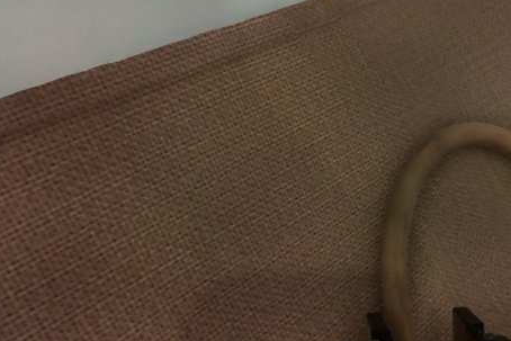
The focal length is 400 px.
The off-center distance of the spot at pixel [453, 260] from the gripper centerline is 1 inch to the right.
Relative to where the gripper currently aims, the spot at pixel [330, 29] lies 2 inches to the left and 6 inches up.
